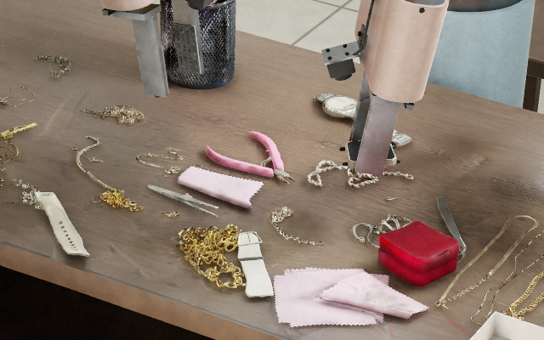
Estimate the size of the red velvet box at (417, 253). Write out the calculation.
True size ≈ 7.3 cm
Opposite edges: (380, 234), (452, 271)
Apparent size = √((452 - 380)² + (271 - 234)²) = 81 px
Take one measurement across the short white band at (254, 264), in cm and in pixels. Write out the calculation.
True size ≈ 2.2 cm
Opposite edges: (241, 267), (264, 262)
Apparent size = √((264 - 241)² + (267 - 262)²) = 24 px
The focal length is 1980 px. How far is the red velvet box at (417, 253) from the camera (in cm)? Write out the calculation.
Depth = focal length × true size / apparent size = 1980 × 7.3 / 81 = 178.4 cm
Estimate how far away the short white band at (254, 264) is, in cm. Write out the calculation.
Depth = focal length × true size / apparent size = 1980 × 2.2 / 24 = 181.5 cm
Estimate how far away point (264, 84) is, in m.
2.101
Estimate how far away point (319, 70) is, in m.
2.136
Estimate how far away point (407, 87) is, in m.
1.716
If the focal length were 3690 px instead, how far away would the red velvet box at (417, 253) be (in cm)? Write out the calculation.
Depth = focal length × true size / apparent size = 3690 × 7.3 / 81 = 332.6 cm
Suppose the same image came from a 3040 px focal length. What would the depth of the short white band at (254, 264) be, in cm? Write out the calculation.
Depth = focal length × true size / apparent size = 3040 × 2.2 / 24 = 278.7 cm
